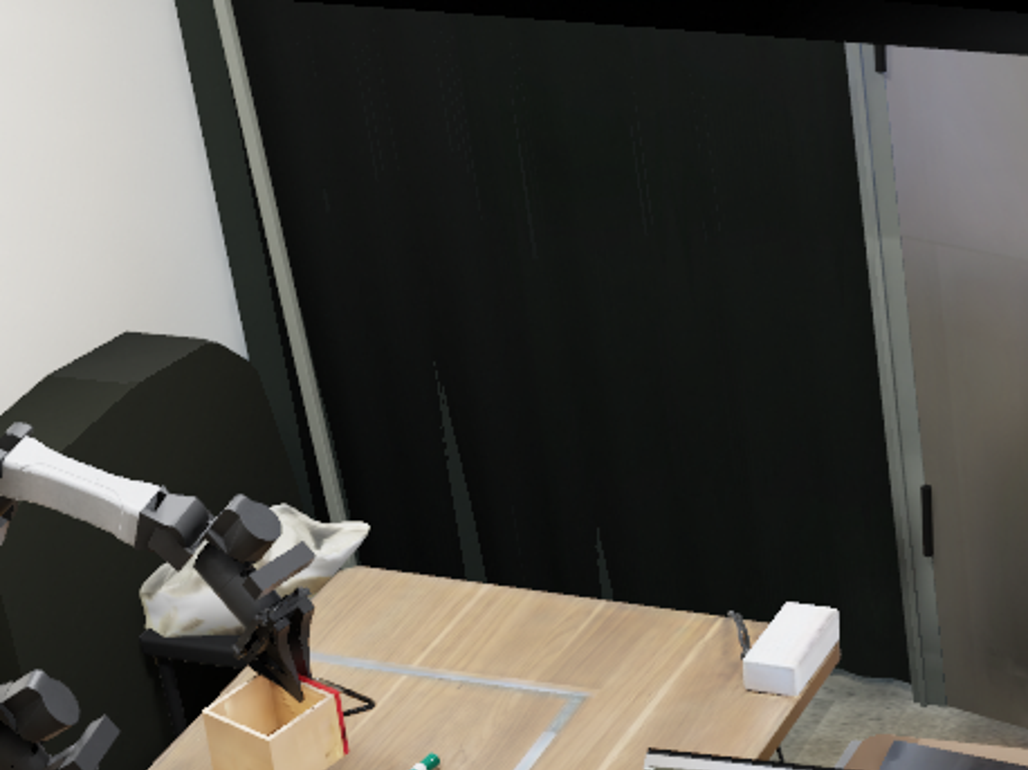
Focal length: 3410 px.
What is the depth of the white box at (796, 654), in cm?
426.2
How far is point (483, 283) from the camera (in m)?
5.696
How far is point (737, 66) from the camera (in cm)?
529.3
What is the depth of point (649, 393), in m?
5.682
